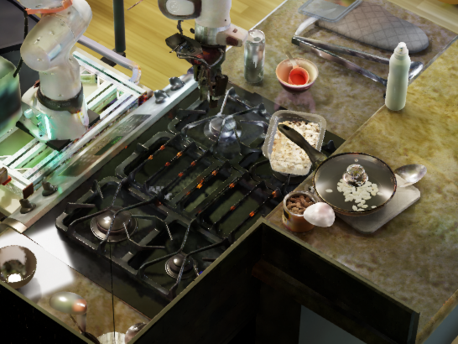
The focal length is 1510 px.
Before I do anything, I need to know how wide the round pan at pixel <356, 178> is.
0.19 m
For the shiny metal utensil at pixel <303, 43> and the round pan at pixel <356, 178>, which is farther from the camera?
The shiny metal utensil
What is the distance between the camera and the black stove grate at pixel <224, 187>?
3.91 m
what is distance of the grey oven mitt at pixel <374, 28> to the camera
4.33 m
